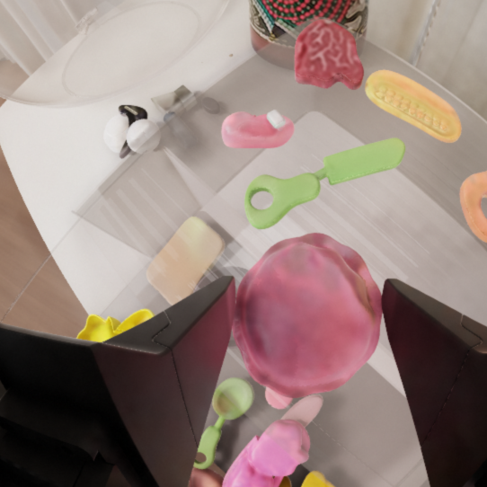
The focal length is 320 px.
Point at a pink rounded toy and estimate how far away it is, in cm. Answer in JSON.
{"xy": [266, 135], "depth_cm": 16.6}
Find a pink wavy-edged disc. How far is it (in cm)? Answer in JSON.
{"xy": [323, 285], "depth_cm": 10.0}
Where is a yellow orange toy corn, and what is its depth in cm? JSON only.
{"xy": [430, 119], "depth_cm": 16.8}
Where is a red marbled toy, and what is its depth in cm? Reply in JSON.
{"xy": [320, 57], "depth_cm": 18.1}
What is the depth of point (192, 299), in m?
0.085
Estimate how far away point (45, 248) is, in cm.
102.2
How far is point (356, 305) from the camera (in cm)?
9.9
